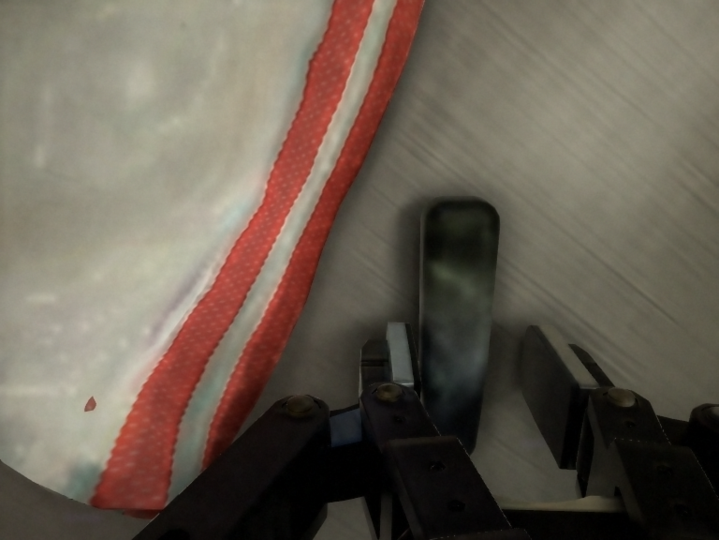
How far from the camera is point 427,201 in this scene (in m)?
0.161

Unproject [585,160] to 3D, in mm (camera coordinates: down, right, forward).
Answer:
(-29, 60, 159)

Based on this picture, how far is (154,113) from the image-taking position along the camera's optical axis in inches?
5.02

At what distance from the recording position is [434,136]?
0.156 meters

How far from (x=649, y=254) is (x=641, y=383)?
0.040 meters

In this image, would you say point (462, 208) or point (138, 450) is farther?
point (462, 208)

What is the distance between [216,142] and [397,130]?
48mm

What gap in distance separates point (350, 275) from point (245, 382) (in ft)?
0.157

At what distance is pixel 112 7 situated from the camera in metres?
0.117

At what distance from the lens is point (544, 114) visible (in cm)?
15.5

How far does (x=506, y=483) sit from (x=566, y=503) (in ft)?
0.317

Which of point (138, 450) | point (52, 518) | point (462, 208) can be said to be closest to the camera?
point (138, 450)

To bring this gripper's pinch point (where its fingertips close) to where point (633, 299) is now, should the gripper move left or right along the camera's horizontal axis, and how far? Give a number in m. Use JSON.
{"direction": "right", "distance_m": 0.048}

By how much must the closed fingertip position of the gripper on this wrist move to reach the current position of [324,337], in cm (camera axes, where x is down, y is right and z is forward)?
(-0.5, -4.1, 0.2)

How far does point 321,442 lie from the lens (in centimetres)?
11.5

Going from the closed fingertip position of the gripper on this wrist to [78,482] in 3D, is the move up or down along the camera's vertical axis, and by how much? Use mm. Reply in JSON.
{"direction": "down", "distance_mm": 18}

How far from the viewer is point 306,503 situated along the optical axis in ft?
0.385

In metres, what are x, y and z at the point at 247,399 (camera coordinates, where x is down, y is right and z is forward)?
(0.029, -0.025, 0.133)

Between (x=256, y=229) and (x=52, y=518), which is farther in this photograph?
(x=52, y=518)

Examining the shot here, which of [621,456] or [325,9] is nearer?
[621,456]

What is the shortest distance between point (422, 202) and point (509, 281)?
0.034 m

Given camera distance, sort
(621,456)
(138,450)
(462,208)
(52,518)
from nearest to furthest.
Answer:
(621,456) < (138,450) < (462,208) < (52,518)

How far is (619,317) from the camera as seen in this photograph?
172mm

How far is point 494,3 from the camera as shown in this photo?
5.81 inches

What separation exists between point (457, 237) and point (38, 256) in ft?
0.322

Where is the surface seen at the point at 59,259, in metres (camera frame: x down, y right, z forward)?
(-0.002, -0.068, 0.136)

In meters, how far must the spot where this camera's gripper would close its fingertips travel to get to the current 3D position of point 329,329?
0.040
